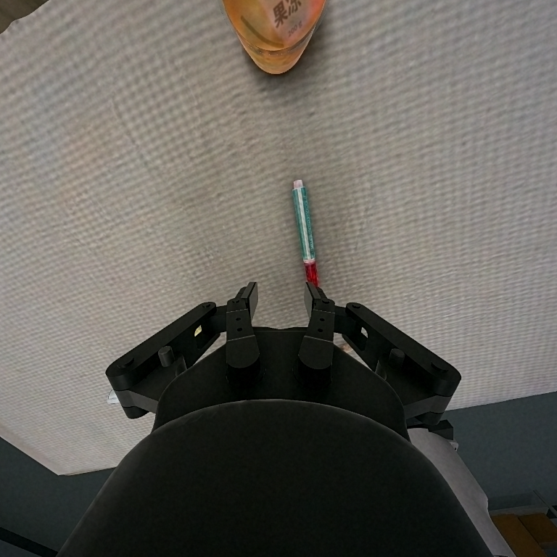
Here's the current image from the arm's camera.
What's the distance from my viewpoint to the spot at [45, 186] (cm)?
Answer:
21.3
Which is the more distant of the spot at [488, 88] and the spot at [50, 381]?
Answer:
spot at [50, 381]
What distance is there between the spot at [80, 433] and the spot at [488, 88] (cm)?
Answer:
94.6
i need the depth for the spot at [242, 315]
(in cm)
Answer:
8.8
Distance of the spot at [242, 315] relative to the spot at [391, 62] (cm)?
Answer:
28.6
